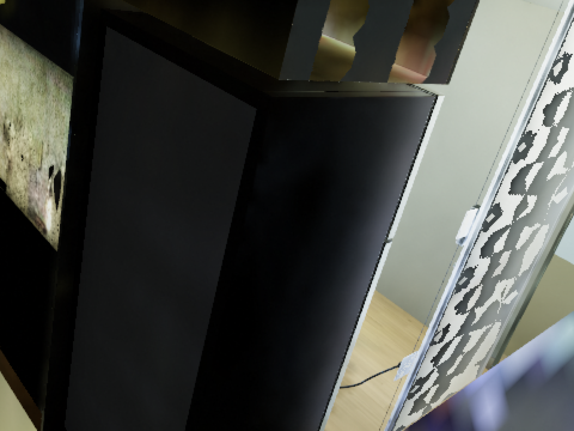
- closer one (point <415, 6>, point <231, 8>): point <231, 8>
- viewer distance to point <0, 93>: 7.3 feet
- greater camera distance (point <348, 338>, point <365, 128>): point <348, 338>
